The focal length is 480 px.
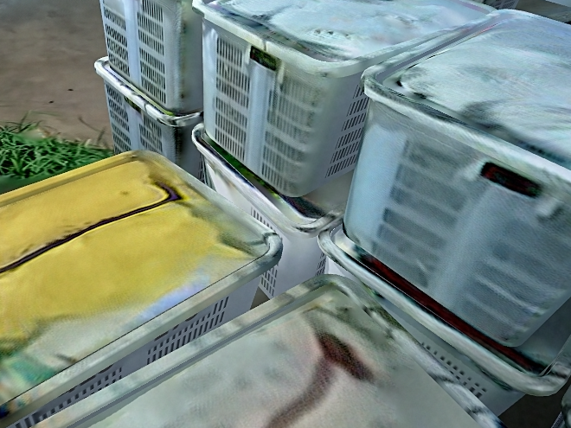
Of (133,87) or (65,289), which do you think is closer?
(65,289)

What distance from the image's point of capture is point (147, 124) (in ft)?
4.609

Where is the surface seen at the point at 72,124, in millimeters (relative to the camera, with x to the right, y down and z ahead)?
(-862, -357, 1832)

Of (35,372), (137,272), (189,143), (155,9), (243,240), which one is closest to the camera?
(35,372)

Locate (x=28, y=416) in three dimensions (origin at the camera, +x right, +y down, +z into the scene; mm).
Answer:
(-390, 304, 712)

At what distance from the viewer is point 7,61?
7.054ft

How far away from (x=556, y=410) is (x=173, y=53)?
1.261m

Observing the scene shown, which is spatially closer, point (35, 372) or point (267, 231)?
point (35, 372)

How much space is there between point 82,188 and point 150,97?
1.513ft

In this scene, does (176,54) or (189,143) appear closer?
(176,54)

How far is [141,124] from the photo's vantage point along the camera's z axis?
143.5 centimetres

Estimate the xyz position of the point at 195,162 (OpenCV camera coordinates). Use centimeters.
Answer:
(-28.9, -16.1, 148.0)

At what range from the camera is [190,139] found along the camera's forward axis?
1.393 m

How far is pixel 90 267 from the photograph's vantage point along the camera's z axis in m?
0.834

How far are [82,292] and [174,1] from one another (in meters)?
0.716

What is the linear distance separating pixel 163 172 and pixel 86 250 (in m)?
0.302

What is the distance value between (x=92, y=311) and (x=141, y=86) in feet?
2.665

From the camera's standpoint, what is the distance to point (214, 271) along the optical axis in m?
0.898

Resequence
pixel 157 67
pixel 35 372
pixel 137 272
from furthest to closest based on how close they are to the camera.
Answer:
pixel 157 67
pixel 137 272
pixel 35 372

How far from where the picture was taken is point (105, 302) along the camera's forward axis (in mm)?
798

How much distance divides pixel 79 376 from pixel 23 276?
23.3cm

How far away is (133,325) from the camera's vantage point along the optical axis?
789mm

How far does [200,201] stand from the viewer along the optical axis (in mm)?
1042
